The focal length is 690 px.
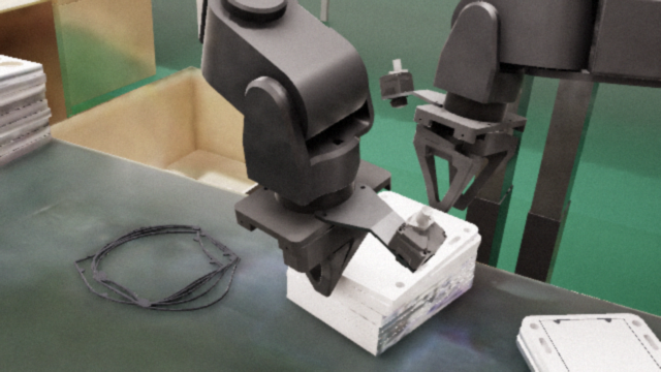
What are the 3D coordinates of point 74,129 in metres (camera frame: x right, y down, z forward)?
(-0.472, -0.104, 1.269)

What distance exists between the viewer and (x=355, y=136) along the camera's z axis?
45.5cm

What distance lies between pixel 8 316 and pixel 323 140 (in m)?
0.32

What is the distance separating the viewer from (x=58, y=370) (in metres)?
0.51

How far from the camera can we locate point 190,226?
69.7cm

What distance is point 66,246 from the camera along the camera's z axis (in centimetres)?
65.8

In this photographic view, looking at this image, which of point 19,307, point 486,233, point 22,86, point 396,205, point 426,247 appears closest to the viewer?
point 426,247

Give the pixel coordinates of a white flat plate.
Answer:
[607,355]

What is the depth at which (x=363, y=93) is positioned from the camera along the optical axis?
1.455 feet

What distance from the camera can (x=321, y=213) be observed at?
0.46 metres

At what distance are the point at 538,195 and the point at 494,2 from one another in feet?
1.73

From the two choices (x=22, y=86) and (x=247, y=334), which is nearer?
(x=247, y=334)

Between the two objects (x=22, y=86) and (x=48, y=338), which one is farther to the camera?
(x=22, y=86)

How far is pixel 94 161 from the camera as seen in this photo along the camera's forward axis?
0.82 metres

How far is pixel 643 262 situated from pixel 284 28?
1.91 meters

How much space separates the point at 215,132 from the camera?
62.83 inches

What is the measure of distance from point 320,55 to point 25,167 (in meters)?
0.51

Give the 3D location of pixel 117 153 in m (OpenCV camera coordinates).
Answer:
(-0.433, -0.066, 1.394)
